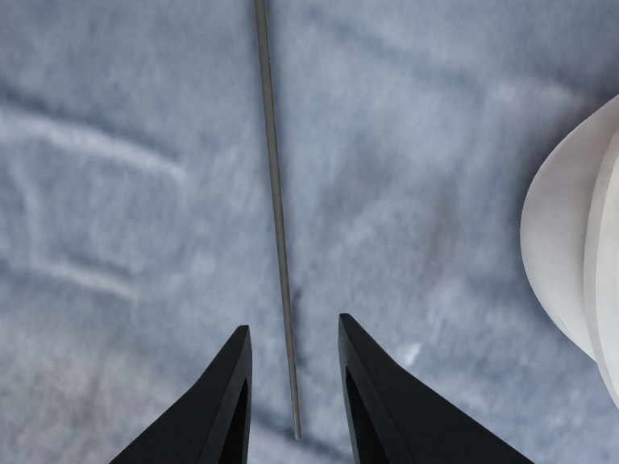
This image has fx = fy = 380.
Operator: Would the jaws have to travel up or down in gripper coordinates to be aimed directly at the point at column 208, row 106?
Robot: up
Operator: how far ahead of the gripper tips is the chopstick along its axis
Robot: about 5 in
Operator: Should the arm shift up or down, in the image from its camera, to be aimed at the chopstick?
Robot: up
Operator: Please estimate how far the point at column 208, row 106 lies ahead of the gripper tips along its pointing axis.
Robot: about 5 in
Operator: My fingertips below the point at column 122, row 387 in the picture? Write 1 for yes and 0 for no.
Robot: 0
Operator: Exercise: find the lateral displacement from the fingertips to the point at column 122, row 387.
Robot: left: 4 in
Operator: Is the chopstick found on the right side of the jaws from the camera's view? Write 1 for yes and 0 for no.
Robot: 0
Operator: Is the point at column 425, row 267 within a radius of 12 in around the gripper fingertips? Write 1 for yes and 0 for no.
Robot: 1
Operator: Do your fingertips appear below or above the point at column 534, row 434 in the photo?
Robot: above
